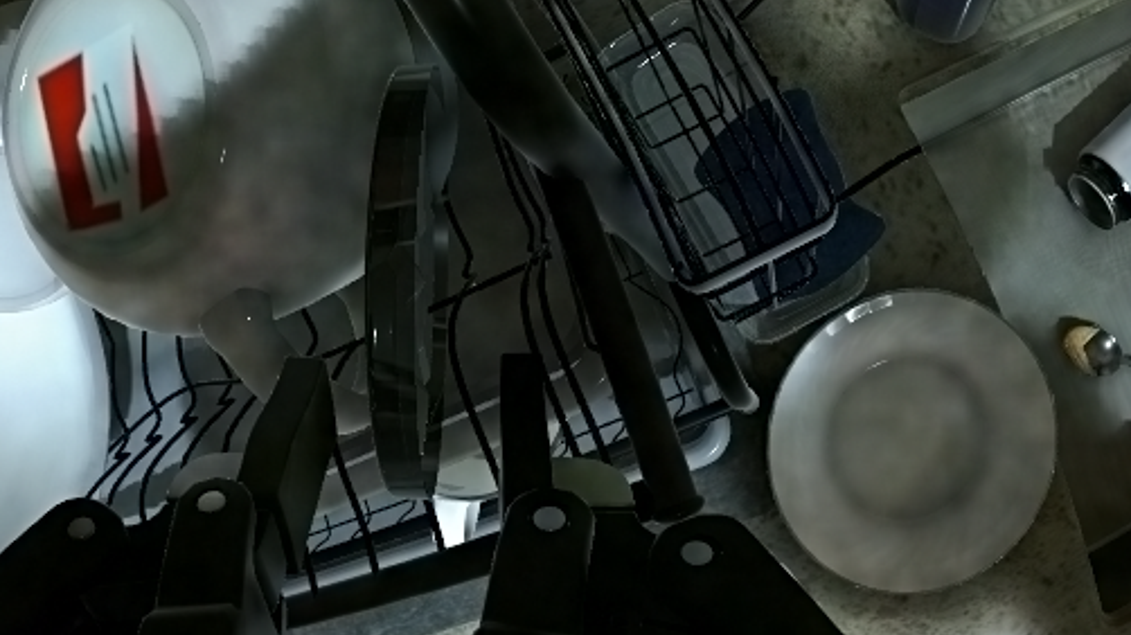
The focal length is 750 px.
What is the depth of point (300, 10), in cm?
14.2
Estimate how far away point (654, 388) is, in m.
0.157
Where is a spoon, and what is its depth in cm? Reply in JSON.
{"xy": [1091, 352], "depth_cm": 50.1}
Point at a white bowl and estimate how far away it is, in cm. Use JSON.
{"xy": [967, 467], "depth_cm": 40.8}
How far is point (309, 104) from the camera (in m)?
0.144
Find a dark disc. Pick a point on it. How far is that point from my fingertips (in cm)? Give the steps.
Where the fingertips would meet: pixel (416, 391), depth ≈ 14.2 cm
Dark disc: pixel (406, 282), depth ≈ 12.9 cm
Forward = object depth - fingertip depth = 12.9 - 14.2 = -1.3 cm
Right of the fingertips ≈ 0.0 cm
Down from the fingertips ≈ -2.0 cm
Distance = √(forward² + right² + down²) = √((-1.3)² + 0.0² + (-2.0)²) = 2.4 cm
